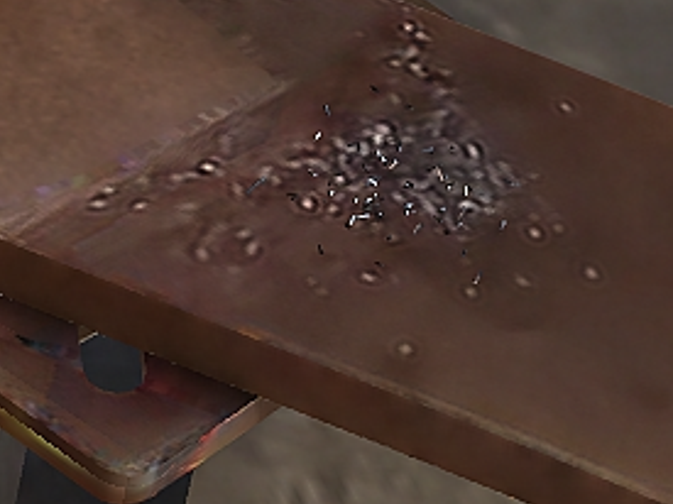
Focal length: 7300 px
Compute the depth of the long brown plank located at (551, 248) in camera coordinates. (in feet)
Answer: about 6 ft
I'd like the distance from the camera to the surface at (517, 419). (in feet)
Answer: about 6 ft
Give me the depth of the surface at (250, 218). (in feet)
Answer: about 6 ft
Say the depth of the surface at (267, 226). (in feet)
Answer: about 6 ft
